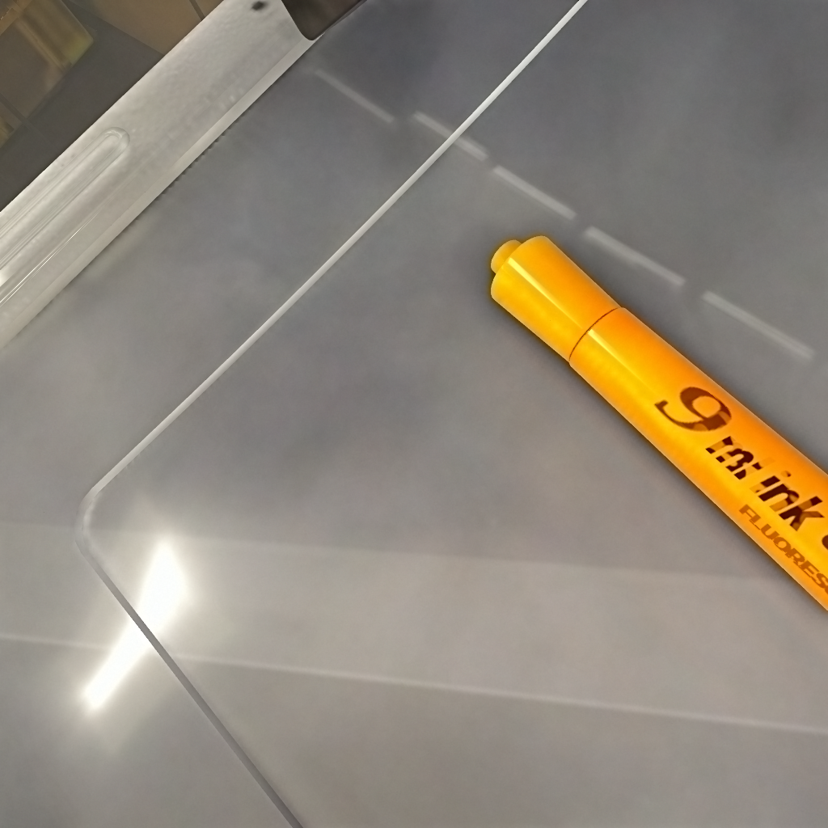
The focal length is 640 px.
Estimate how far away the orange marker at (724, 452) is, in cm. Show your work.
True size ≈ 1.7 cm
Edge pixels: (694, 484), (758, 417)
Size in the image = sqrt((758 - 694)^2 + (484 - 417)^2) = 93 px
Distance from the camera = focal length * true size / size in the image = 640 * 1.7 / 93 = 11.7 cm
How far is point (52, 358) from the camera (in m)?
0.17
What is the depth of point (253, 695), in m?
0.14
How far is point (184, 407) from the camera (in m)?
0.16
